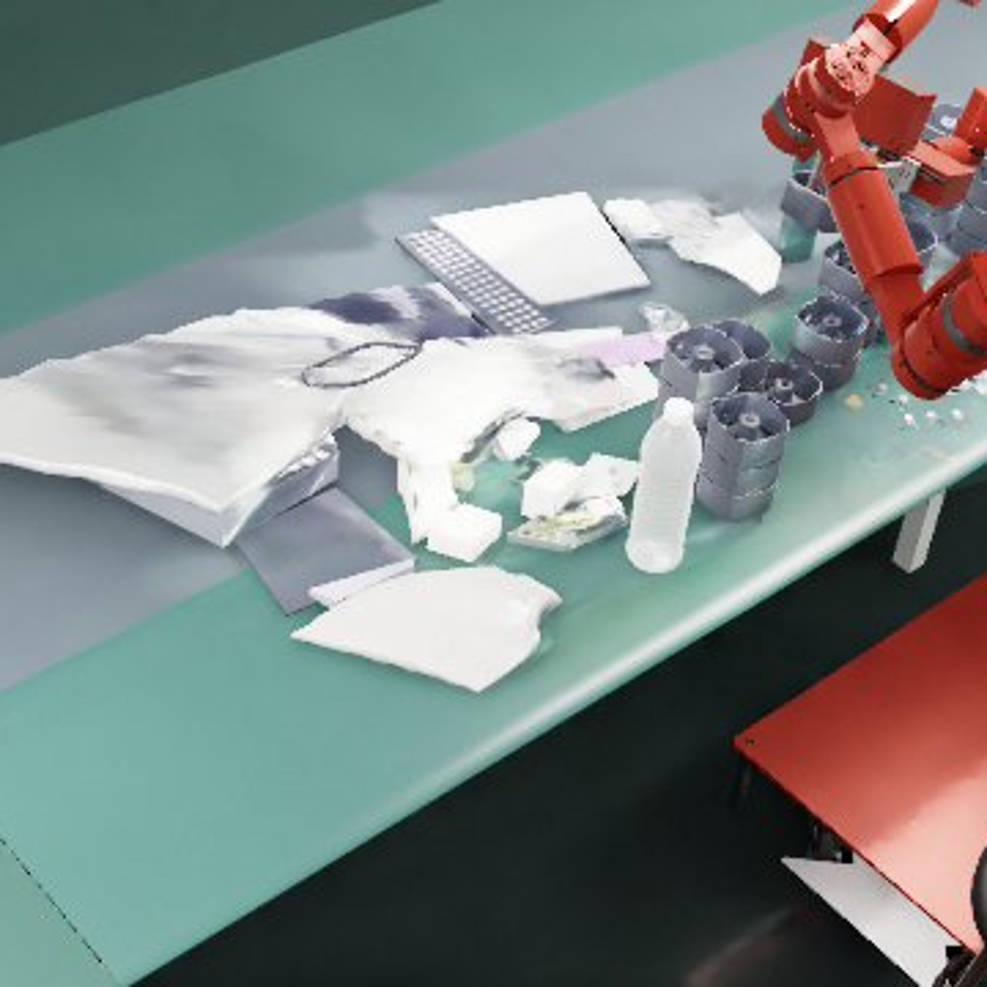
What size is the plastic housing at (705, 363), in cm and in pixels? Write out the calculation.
Physical span ≈ 9.2 cm
Opposite edges: (663, 363), (742, 363)
Span in pixels = 742 − 663 = 79 px
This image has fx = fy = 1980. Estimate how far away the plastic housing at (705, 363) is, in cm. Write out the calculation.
Distance from the camera = focal length × physical span / span in pixels = 1980 × 9.2 / 79 = 230.6 cm
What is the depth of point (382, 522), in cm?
229.4
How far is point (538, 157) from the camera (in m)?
2.912
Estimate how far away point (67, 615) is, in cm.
214.4
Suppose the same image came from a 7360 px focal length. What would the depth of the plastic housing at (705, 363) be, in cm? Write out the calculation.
Distance from the camera = focal length × physical span / span in pixels = 7360 × 9.2 / 79 = 857.1 cm
